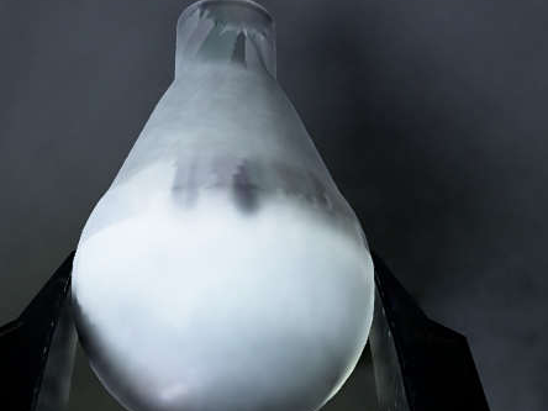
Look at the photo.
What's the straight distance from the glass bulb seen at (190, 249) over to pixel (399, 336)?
1.5 in

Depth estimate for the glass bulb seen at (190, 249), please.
5.7 in

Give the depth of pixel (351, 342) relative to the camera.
6.2 in

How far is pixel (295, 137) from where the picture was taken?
6.7 in

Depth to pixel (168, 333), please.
5.7 in

